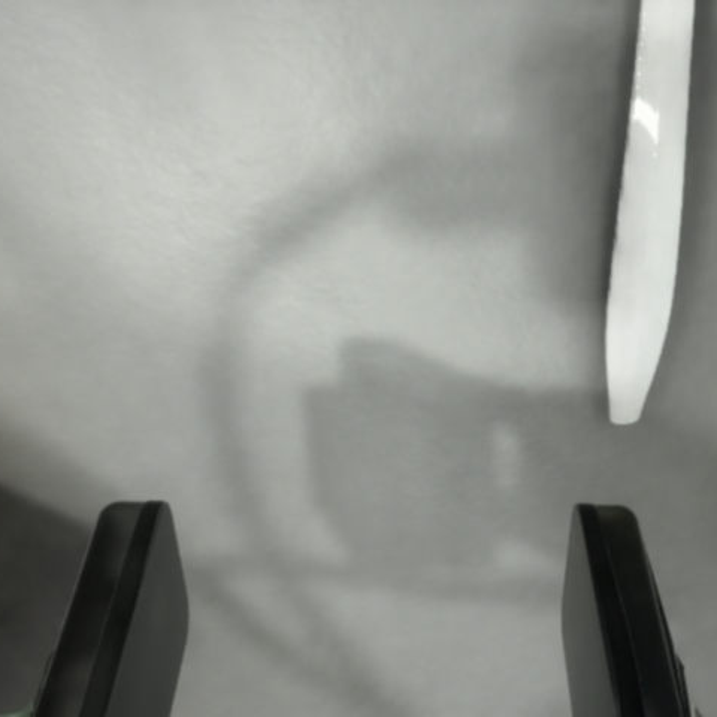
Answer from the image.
(1) which way to nudge the arm for the fork, left or right
Solution: right
(2) Give me the depth of the fork. I need it in metres. Roughly is fine. Digits only.
Solution: 0.15
(3) Does aligning the hand with the spot at pixel <643, 8> involve moving right?
Solution: yes
(4) Compute the lateral displacement of the spot at pixel <647, 61> from the center of the fingertips. I need it in metres. Roughly is fine. Digits only. Use signs: + is left.
Solution: -0.03
(5) Looking down the gripper's axis, how far ahead of the tips is the spot at pixel <647, 61>, in metres? Roughly is fine. Digits only.
Solution: 0.04
(6) How far forward until the jaws are level with the spot at pixel <643, 8>, in metres? Roughly is fine. Digits only.
Solution: 0.04
